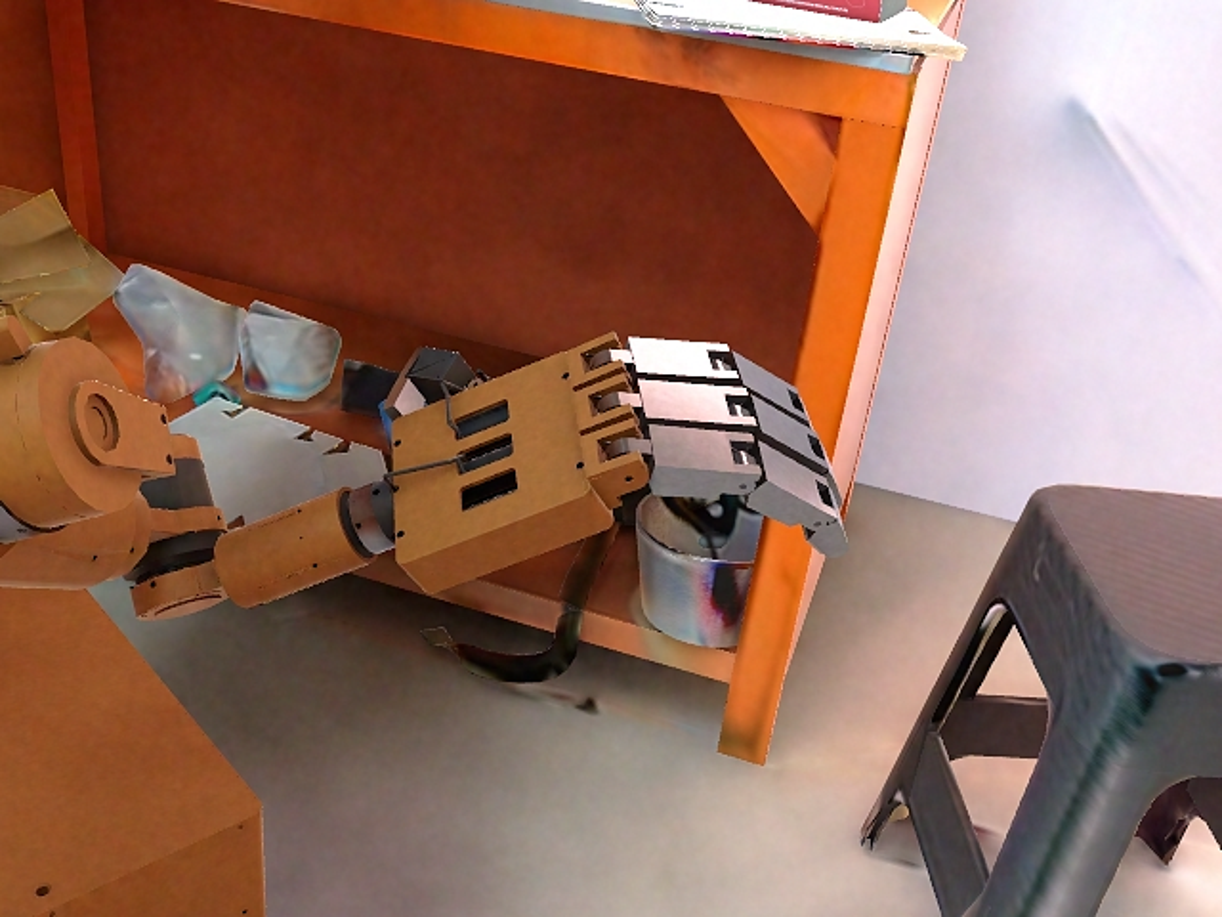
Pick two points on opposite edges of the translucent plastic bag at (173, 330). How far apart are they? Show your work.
Actual size: about 18.1 cm
Opposite edges: (146, 395), (192, 288)
Apparent size = sqrt((192 - 146)^2 + (395 - 288)^2) = 116 px
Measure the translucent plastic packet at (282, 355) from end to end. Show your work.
Actual size: about 14.1 cm
Opposite edges: (239, 341), (331, 372)
Apparent size = sqrt((331 - 239)^2 + (372 - 341)^2) = 97 px
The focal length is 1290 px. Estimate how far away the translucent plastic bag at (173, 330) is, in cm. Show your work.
Distance from the camera = focal length * actual size / apparent size = 1290 * 18.1 / 116 = 201.3 cm
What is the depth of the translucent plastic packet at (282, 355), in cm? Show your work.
Distance from the camera = focal length * actual size / apparent size = 1290 * 14.1 / 97 = 187.5 cm
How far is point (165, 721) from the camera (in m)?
1.08
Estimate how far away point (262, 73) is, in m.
2.12
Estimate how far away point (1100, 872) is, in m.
1.09
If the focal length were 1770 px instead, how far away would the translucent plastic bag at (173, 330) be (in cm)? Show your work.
Distance from the camera = focal length * actual size / apparent size = 1770 * 18.1 / 116 = 276.2 cm
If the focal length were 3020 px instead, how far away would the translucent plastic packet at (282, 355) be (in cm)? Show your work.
Distance from the camera = focal length * actual size / apparent size = 3020 * 14.1 / 97 = 439.0 cm
